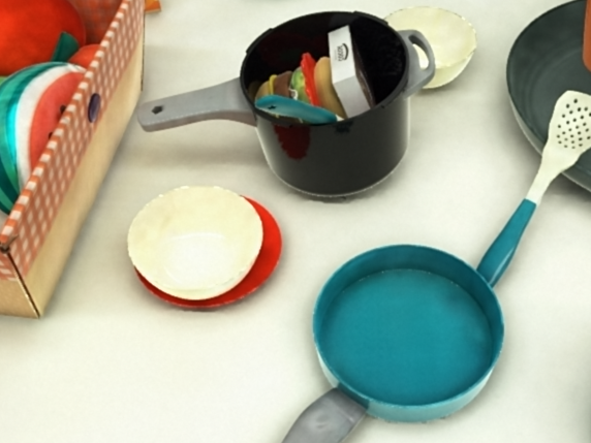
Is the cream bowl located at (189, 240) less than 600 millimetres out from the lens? yes
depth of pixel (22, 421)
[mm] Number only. 424
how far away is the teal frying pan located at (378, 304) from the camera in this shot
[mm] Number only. 454
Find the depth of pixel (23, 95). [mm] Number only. 455
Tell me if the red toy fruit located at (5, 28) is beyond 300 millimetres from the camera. yes
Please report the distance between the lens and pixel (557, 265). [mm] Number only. 470
